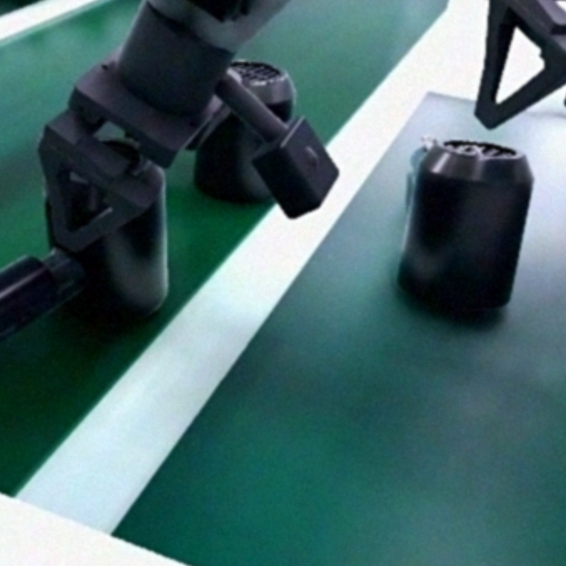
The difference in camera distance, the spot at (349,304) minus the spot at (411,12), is -777 millimeters.
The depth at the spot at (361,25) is 1356 millimeters.
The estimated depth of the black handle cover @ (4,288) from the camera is 550 millimeters.
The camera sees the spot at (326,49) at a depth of 1237 millimeters.
